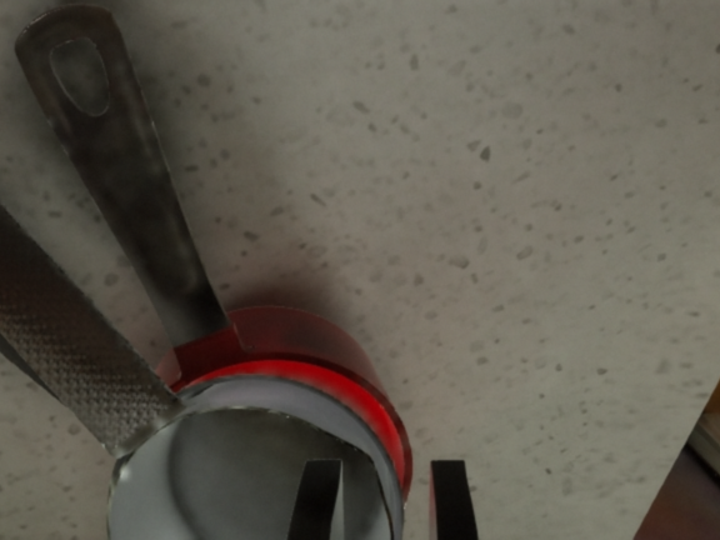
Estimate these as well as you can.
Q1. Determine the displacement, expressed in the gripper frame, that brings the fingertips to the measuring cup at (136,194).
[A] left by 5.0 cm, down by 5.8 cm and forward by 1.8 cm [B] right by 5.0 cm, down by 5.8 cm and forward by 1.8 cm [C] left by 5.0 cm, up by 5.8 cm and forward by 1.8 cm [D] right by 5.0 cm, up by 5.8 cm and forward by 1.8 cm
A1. [C] left by 5.0 cm, up by 5.8 cm and forward by 1.8 cm

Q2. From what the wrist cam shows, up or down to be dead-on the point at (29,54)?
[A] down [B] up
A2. [B] up

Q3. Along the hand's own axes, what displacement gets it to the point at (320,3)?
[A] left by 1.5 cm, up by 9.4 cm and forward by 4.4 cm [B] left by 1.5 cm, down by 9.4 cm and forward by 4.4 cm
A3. [A] left by 1.5 cm, up by 9.4 cm and forward by 4.4 cm

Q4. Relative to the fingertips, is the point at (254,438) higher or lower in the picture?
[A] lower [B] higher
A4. [B] higher

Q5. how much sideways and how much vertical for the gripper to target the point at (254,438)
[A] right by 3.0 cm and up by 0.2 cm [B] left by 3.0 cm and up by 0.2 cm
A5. [B] left by 3.0 cm and up by 0.2 cm

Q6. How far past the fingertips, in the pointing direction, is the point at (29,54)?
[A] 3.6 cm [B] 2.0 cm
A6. [B] 2.0 cm

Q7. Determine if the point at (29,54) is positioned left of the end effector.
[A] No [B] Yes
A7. [B] Yes

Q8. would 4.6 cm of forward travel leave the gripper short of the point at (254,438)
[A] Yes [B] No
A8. [B] No

